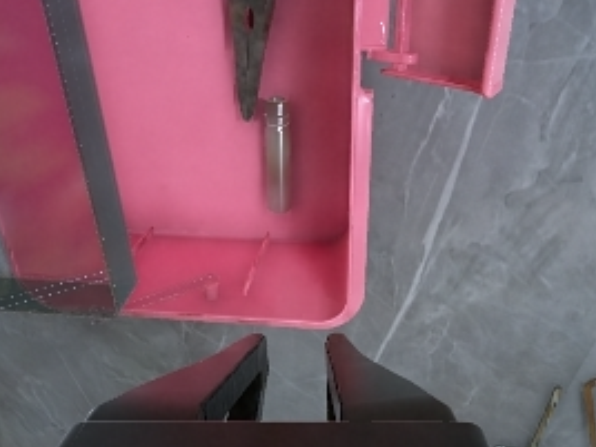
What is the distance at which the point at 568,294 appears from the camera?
0.914 ft

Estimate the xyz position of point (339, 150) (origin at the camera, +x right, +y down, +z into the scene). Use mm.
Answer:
(22, -35, 262)

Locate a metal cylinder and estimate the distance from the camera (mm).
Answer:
[274,147], 253 mm

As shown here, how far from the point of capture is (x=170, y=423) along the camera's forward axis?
83 mm

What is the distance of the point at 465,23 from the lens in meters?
0.16

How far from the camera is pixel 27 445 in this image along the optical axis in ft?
1.35

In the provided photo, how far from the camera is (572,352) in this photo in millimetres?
294

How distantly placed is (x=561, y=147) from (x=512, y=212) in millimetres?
39

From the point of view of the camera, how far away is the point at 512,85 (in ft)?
0.78

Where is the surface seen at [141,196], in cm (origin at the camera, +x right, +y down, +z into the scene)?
(-8.3, -1.3, 29.2)

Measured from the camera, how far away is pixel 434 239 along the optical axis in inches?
10.92

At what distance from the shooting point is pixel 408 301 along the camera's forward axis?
0.976 feet

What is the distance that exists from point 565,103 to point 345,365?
18.7cm
